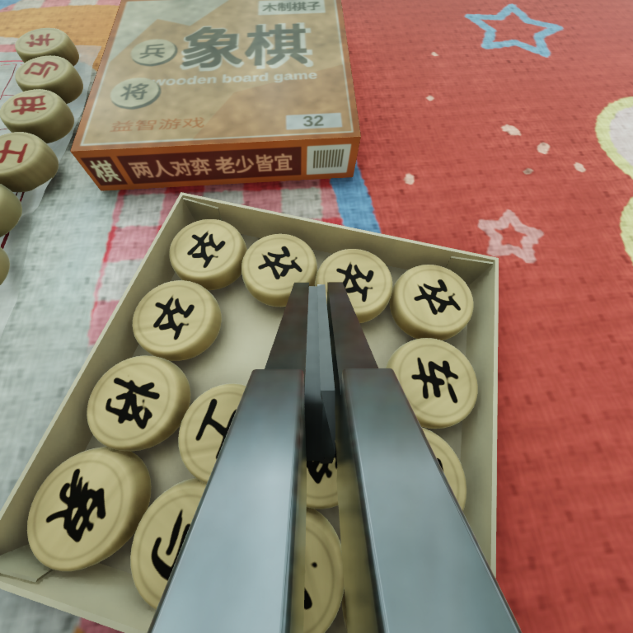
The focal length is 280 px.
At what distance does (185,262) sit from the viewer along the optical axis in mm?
102

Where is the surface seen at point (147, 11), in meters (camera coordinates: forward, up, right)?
(0.156, 0.170, -0.094)

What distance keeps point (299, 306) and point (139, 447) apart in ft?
0.21

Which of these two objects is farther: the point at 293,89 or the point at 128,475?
the point at 293,89

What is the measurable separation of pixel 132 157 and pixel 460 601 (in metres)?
0.16

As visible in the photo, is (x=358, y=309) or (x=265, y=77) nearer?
(x=358, y=309)

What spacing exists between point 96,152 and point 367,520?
0.16 m

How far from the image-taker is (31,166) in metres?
0.12

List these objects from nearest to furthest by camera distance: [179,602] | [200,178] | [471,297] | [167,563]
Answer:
1. [179,602]
2. [167,563]
3. [471,297]
4. [200,178]

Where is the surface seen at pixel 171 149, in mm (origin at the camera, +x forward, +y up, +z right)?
(118, 70, -61)

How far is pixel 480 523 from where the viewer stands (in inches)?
2.90

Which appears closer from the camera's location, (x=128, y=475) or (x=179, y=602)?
(x=179, y=602)

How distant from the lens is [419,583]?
0.02 meters

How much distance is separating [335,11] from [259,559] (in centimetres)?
23.3

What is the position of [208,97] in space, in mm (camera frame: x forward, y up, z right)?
(129, 101, -49)

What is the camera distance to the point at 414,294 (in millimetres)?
98

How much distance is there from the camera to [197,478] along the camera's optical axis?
78 millimetres

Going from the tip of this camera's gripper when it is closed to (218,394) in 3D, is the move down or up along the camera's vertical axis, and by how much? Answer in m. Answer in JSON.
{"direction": "down", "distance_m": 0.026}

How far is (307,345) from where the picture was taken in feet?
0.17

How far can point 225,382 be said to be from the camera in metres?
0.10

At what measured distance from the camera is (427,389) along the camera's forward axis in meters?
0.09

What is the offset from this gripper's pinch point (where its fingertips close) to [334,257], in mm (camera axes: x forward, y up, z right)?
(24, 20, 6)

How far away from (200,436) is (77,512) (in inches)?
1.37

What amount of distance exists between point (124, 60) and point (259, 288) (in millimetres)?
145

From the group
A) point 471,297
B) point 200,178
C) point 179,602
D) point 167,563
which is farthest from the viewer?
point 200,178

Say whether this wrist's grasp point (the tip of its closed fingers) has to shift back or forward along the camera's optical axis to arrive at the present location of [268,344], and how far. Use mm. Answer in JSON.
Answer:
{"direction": "forward", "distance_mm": 24}

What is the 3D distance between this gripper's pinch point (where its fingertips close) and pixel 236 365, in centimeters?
4.1
